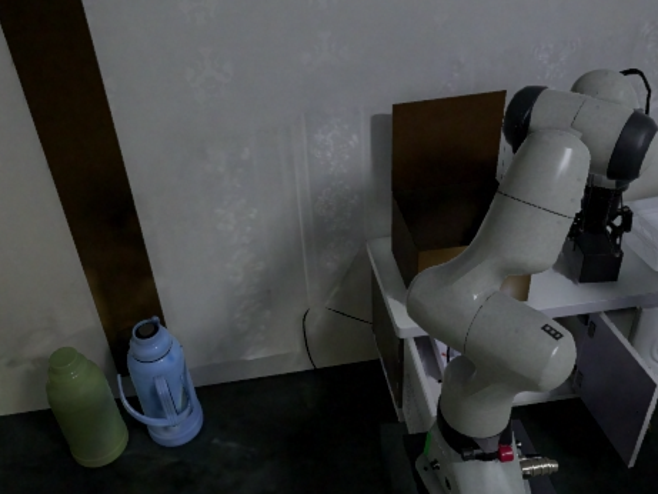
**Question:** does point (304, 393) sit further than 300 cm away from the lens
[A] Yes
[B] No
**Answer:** B

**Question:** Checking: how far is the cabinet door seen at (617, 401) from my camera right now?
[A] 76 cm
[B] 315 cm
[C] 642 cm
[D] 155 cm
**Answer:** D

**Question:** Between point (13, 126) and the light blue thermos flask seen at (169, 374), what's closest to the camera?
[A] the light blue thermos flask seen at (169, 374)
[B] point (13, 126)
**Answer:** B

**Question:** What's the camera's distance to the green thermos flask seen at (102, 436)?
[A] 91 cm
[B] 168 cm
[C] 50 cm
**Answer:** B

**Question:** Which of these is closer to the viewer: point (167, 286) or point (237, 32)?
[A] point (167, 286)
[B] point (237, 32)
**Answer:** B

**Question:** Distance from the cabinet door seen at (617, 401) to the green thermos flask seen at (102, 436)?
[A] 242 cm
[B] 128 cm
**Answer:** B

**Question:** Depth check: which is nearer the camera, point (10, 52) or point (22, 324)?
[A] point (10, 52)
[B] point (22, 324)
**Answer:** A

